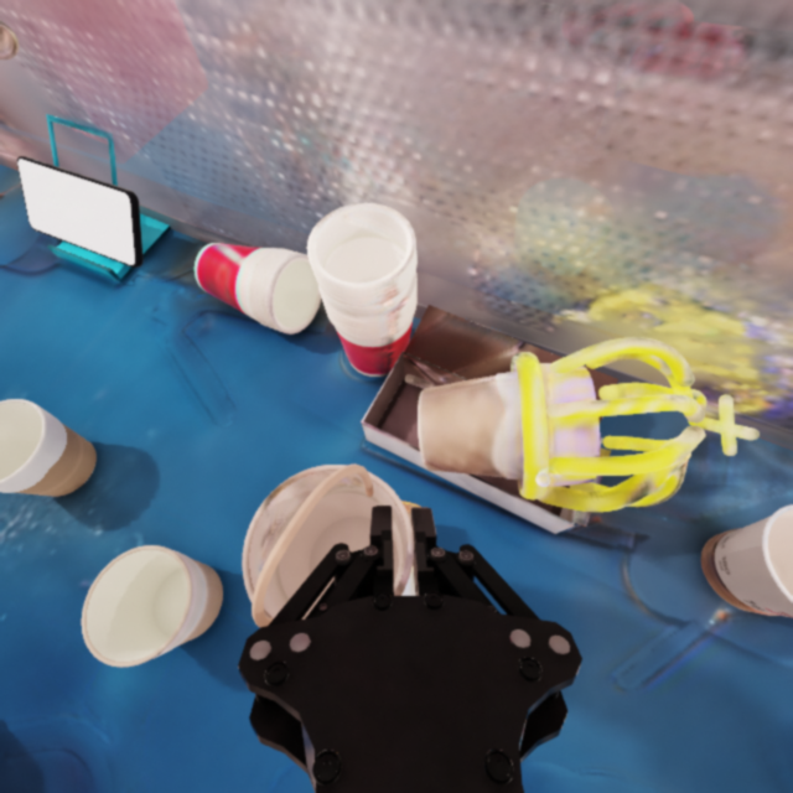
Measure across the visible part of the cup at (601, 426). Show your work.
True span ≈ 18.9 cm
Edge pixels: (420, 452), (733, 408)
Span in the image = √((733 - 420)² + (452 - 408)²) = 316 px
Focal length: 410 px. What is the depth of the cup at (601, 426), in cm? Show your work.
Depth = focal length · true span / span in the image = 410 · 18.9 / 316 = 24.5 cm
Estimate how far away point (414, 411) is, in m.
0.36
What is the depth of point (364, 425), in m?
0.32
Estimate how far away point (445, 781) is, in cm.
8.5
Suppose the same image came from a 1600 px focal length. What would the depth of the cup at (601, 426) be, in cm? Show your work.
Depth = focal length · true span / span in the image = 1600 · 18.9 / 316 = 95.7 cm
